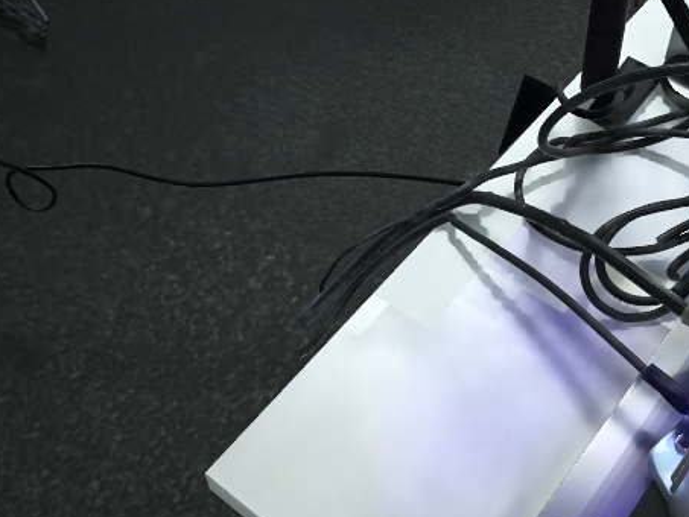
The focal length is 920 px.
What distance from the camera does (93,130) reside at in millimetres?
1821

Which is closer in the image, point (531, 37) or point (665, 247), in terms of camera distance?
point (665, 247)

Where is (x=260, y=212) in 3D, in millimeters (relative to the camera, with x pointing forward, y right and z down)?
(1663, -150, -84)

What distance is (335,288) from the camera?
635 mm

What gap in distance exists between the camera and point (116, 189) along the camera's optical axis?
1722mm

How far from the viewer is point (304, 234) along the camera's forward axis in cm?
162.4

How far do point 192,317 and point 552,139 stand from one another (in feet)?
3.173

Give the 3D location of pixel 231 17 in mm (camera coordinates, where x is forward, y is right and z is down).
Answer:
(2001, -244, -524)

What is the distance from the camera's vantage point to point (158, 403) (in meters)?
1.445

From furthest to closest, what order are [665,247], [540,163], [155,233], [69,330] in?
[155,233]
[69,330]
[540,163]
[665,247]

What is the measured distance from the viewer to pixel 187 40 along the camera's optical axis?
1.965 meters

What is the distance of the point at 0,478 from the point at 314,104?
2.907 feet

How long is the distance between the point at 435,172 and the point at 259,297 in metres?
0.408

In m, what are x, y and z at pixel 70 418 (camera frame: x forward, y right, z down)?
(1.441, -0.421, 0.247)

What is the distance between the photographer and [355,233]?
1617 mm

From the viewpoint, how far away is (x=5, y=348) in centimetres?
152.8

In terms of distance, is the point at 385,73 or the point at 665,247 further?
the point at 385,73

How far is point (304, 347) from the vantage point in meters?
0.589

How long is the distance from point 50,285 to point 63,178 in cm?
24.7

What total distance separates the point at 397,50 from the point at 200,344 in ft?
2.544

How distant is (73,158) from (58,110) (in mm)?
147

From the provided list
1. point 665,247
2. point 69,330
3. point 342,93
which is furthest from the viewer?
point 342,93

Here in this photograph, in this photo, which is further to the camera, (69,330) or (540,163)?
(69,330)
